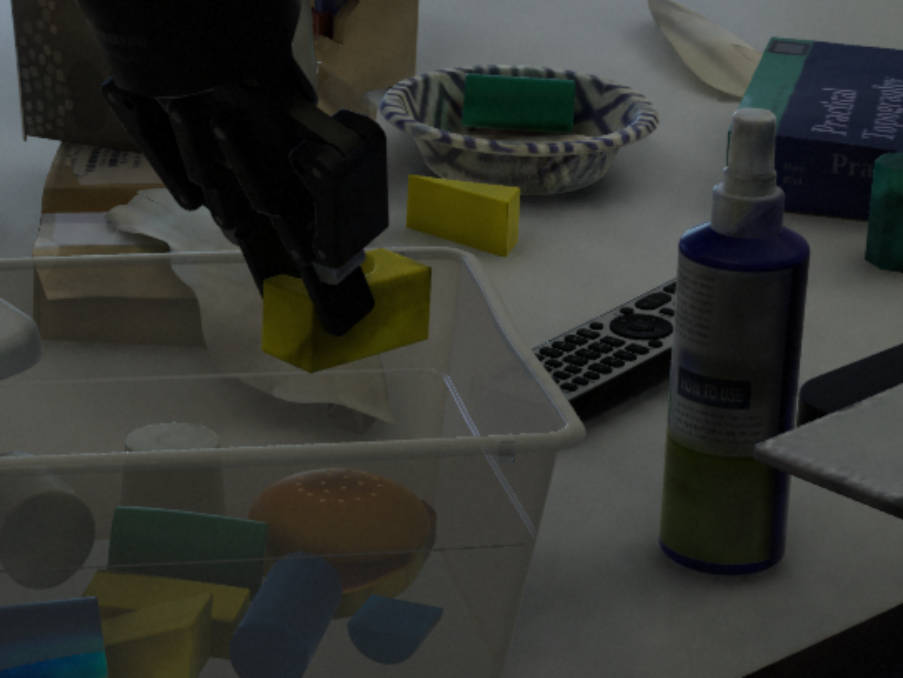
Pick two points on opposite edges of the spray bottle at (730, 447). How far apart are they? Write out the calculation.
Real size ≈ 14.1 cm
Endpoints: (721, 576), (745, 238)
Apparent size = √((745 - 721)² + (576 - 238)²) = 339 px
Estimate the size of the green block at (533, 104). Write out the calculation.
Real size ≈ 6.1 cm
Endpoints: (463, 100), (574, 107)
Apparent size = √((574 - 463)² + (107 - 100)²) = 111 px
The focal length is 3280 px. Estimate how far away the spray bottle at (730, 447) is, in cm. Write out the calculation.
Distance from the camera = focal length · real size / apparent size = 3280 · 14.1 / 339 = 136.4 cm
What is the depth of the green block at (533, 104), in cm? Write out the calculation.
Distance from the camera = focal length · real size / apparent size = 3280 · 6.1 / 111 = 180.3 cm
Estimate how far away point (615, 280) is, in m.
1.639
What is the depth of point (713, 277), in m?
1.279
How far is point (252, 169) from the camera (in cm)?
117.1
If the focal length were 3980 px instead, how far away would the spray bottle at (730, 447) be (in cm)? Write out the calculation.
Distance from the camera = focal length · real size / apparent size = 3980 · 14.1 / 339 = 165.5 cm
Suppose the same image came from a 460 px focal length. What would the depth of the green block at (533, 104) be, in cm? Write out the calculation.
Distance from the camera = focal length · real size / apparent size = 460 · 6.1 / 111 = 25.3 cm
